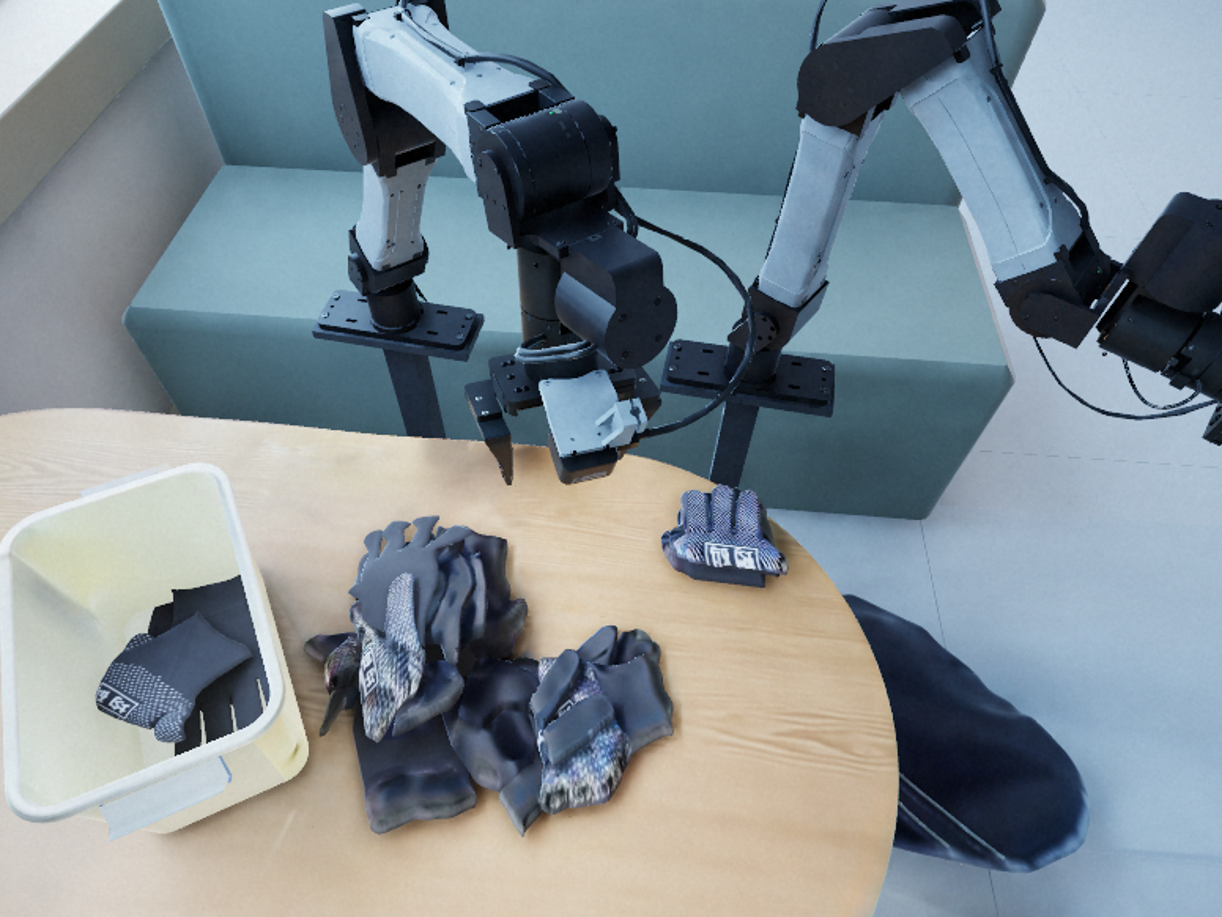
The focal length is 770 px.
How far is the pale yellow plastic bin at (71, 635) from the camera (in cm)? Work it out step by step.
Real size ≈ 29.0 cm
Edges: (81, 497), (173, 830)
Size in pixels = √((173 − 81)² + (830 − 497)²) = 345 px
Depth = focal length × real size / size in pixels = 770 × 29.0 / 345 = 64.7 cm
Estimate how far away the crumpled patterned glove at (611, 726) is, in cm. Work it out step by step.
Real size ≈ 12.2 cm
Edges: (536, 734), (672, 720)
Size in pixels = √((672 − 536)² + (734 − 720)²) = 137 px
Depth = focal length × real size / size in pixels = 770 × 12.2 / 137 = 68.6 cm
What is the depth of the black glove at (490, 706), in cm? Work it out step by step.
Real size ≈ 11.7 cm
Edges: (487, 787), (493, 657)
Size in pixels = √((493 − 487)² + (787 − 657)²) = 130 px
Depth = focal length × real size / size in pixels = 770 × 11.7 / 130 = 69.3 cm
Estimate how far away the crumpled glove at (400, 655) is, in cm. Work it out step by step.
Real size ≈ 5.7 cm
Edges: (360, 661), (424, 653)
Size in pixels = √((424 − 360)² + (661 − 653)²) = 64 px
Depth = focal length × real size / size in pixels = 770 × 5.7 / 64 = 68.6 cm
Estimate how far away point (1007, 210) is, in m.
0.61
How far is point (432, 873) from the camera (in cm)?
63.0
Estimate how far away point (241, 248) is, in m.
1.39
